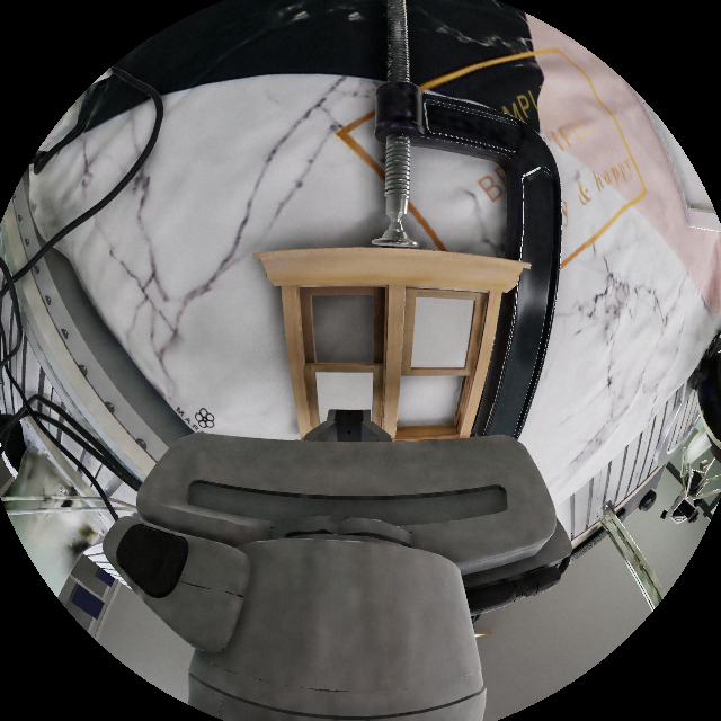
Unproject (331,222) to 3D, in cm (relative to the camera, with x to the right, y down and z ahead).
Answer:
(-1.8, -8.5, 14.8)

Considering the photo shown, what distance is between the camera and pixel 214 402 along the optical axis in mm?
194

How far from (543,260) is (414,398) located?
0.462ft

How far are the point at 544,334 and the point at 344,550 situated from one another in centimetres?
19.1

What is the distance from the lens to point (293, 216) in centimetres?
14.6

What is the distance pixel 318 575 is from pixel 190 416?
0.669 feet

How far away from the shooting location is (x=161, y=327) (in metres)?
0.169

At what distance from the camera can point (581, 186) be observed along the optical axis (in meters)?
0.127

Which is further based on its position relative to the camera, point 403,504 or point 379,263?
point 379,263

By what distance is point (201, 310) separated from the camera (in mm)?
168

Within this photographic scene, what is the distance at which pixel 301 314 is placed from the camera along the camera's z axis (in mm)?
165

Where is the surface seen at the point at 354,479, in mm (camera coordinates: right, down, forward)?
(-3, 52, 109)

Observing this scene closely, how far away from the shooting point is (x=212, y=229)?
0.146m

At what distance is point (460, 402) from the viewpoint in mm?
199

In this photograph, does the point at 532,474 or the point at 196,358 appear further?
the point at 196,358

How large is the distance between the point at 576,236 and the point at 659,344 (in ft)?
0.724

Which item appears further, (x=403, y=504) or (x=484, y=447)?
(x=484, y=447)
